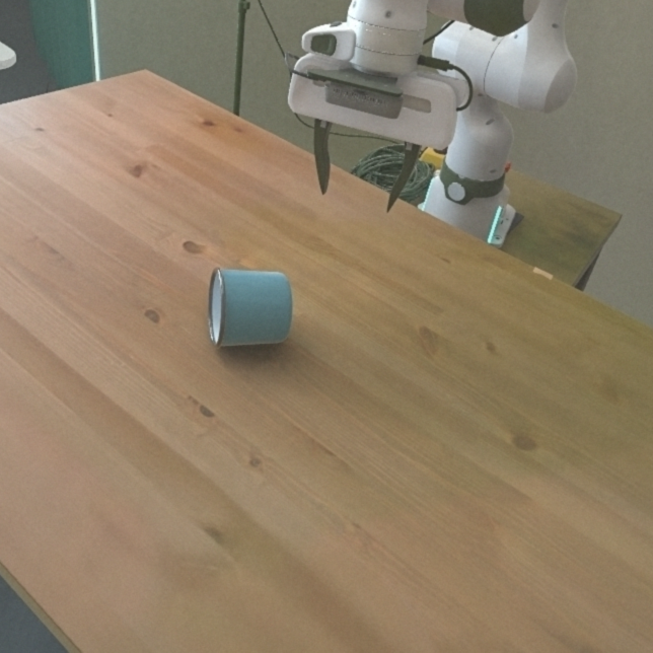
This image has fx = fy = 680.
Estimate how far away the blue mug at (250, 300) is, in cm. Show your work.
Physical size ≈ 8.1 cm
Edges: (250, 270), (250, 344)
Size in pixels = 344 - 270 = 74 px
Distance = focal length * physical size / size in pixels = 680 * 8.1 / 74 = 74.4 cm
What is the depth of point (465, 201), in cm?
124.0
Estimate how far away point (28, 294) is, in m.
0.785
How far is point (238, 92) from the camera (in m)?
1.469
